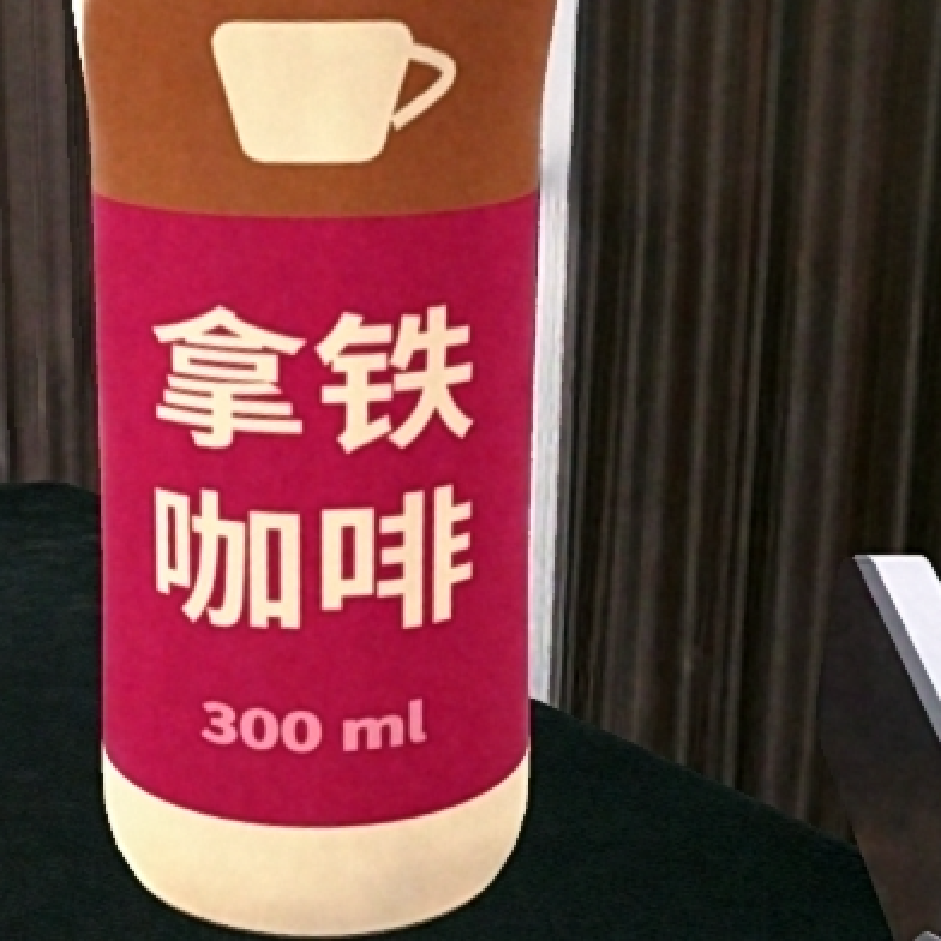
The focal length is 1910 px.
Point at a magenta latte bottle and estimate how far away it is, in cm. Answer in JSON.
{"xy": [315, 716], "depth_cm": 22.5}
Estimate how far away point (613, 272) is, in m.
1.268
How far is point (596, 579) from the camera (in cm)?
132.3
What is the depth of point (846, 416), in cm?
115.5
